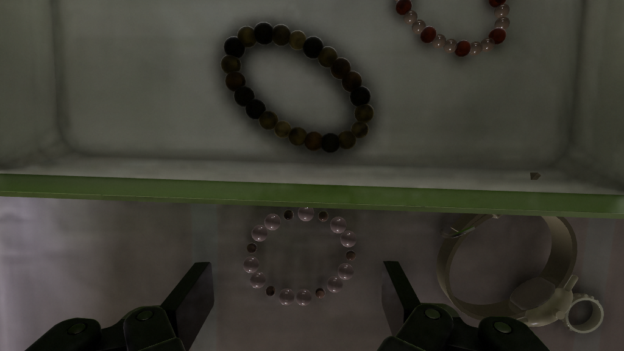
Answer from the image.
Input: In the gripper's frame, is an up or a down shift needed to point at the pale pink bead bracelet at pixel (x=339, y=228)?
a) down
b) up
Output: b) up
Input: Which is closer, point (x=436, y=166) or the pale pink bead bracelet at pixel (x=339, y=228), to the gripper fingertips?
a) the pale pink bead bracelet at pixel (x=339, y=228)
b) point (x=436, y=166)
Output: a) the pale pink bead bracelet at pixel (x=339, y=228)
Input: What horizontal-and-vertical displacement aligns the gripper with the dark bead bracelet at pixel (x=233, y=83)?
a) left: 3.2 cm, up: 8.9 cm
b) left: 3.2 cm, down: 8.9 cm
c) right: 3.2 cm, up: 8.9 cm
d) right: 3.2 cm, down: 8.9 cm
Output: a) left: 3.2 cm, up: 8.9 cm
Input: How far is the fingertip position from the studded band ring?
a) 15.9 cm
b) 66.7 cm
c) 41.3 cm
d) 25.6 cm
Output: a) 15.9 cm
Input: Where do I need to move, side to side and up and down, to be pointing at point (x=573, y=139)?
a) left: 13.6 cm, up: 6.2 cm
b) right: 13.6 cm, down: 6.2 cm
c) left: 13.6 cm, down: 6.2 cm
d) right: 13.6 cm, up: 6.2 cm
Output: d) right: 13.6 cm, up: 6.2 cm
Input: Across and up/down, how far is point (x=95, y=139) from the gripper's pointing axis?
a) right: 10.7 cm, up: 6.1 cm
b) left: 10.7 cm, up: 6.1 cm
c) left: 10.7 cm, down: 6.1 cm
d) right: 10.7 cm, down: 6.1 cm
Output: b) left: 10.7 cm, up: 6.1 cm
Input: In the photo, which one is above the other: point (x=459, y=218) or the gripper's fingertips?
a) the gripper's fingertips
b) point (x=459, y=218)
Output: b) point (x=459, y=218)
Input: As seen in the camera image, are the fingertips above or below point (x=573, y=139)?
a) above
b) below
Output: b) below
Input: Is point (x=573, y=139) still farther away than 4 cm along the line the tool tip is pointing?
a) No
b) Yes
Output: a) No
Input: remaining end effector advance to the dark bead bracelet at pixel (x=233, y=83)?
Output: 1.8 cm
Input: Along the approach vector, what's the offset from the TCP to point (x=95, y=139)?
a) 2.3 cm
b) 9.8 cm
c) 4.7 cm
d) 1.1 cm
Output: a) 2.3 cm
